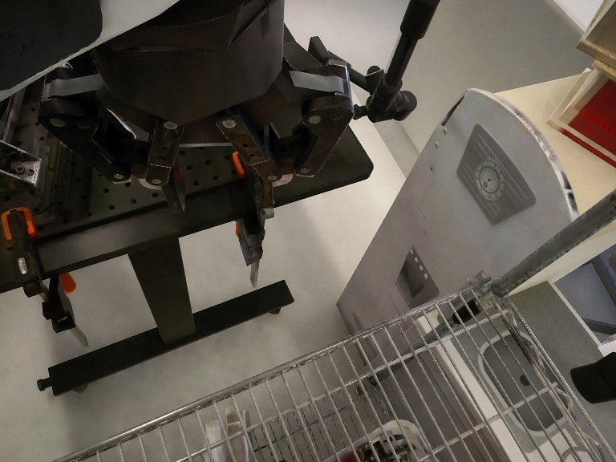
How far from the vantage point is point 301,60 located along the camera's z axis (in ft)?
2.231

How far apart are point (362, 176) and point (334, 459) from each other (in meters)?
0.592

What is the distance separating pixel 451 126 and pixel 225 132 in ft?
1.787

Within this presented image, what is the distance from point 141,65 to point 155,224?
0.421m

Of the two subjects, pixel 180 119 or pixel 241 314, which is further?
pixel 241 314

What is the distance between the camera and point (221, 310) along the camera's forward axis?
120.2cm

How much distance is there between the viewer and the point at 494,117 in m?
0.597

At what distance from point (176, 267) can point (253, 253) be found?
0.267 meters

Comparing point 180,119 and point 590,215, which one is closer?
point 180,119

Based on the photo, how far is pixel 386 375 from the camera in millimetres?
1029

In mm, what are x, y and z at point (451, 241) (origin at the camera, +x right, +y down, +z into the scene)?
(237, 17, 755)

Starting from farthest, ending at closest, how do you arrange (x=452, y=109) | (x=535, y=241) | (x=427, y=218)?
(x=427, y=218) > (x=452, y=109) > (x=535, y=241)

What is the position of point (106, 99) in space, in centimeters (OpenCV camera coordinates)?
(-8.5, -5.5, 19.2)

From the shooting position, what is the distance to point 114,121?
0.784 feet

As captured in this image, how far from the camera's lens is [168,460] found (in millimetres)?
461

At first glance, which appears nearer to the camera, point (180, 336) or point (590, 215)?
point (590, 215)

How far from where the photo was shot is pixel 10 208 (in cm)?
51.4

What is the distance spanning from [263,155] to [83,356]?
106.3 centimetres

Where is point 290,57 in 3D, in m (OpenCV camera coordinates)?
(-0.026, -0.259, 0.680)

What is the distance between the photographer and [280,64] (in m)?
0.185

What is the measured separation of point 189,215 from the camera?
55.9cm

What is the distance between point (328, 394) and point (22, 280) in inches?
13.37

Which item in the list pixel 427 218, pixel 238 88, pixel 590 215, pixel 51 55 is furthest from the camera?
pixel 427 218
